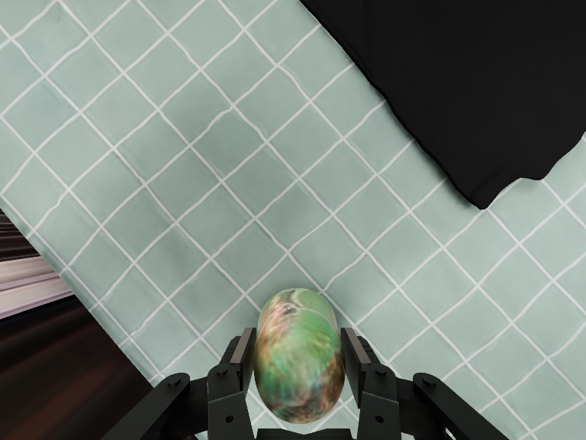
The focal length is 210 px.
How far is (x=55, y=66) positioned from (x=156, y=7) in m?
0.090

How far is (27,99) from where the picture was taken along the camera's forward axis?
0.162 metres

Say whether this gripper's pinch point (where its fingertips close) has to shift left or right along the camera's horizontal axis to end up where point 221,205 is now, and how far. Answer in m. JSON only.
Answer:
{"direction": "left", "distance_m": 0.058}

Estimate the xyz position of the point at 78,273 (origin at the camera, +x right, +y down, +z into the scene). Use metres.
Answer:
(-0.172, 0.043, 0.171)

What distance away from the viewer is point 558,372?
0.526 feet

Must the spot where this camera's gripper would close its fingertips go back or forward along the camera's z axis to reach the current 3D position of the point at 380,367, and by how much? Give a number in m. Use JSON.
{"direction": "back", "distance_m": 0.040}

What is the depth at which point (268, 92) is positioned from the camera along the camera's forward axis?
16.4 cm

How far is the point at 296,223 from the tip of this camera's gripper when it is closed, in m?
0.082

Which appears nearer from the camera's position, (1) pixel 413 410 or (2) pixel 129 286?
(1) pixel 413 410

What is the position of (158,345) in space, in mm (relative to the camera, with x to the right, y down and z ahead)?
(-106, 99, 168)

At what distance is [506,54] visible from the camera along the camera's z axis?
0.161 m

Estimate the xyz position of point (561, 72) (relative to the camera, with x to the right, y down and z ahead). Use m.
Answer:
(0.203, -0.111, 0.161)

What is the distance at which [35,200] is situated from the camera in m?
0.166

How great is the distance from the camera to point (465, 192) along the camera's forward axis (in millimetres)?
153

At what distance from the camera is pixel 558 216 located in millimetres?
165

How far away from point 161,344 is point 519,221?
0.296m

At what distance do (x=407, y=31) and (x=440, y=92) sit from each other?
0.170ft

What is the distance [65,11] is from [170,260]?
0.208 m

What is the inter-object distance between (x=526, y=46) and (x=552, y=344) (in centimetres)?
22.6

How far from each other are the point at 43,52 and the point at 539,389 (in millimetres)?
458

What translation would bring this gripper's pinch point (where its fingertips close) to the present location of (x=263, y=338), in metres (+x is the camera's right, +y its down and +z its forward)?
(-0.020, -0.013, -0.018)

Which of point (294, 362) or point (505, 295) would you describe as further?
point (505, 295)

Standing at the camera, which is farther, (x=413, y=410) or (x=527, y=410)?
(x=527, y=410)

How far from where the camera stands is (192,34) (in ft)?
0.539

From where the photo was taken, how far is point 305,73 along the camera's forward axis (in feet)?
0.537
